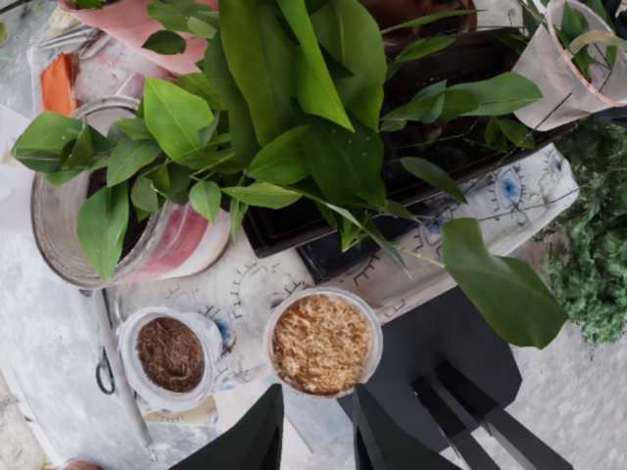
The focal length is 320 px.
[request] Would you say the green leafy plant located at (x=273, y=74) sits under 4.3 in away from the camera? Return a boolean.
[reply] false
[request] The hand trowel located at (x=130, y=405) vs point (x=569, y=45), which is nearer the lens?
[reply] point (x=569, y=45)
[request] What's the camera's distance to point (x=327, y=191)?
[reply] 6.2 in
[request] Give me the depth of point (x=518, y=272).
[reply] 7.3 in
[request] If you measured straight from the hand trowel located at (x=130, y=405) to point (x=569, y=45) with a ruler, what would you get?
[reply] 18.9 in
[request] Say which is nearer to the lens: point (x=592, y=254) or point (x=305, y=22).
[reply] point (x=305, y=22)
